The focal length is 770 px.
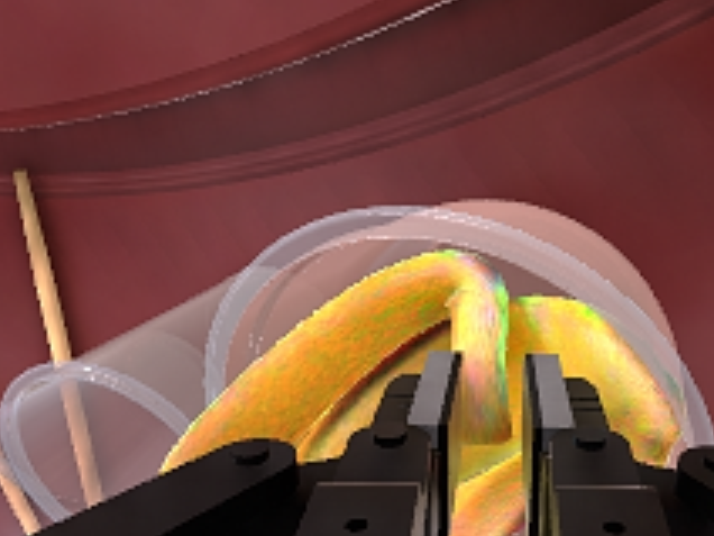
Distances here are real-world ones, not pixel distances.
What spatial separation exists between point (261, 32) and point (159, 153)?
9.0 centimetres

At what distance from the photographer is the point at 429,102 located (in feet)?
0.736

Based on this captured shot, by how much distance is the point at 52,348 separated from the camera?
0.339 m

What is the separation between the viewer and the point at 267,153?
258 millimetres

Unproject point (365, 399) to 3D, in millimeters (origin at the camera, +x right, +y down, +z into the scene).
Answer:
(4, 32, 189)

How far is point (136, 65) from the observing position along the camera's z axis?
0.222 m

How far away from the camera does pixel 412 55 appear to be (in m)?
0.221

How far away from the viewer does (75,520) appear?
0.324ft

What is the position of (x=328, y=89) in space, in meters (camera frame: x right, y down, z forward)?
(-0.004, -0.051, 0.238)

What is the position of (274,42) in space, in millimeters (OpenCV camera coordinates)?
(-16, -53, 199)

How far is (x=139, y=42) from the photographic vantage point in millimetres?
218

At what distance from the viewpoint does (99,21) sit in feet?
0.725

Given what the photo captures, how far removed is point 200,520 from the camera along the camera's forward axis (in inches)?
3.86
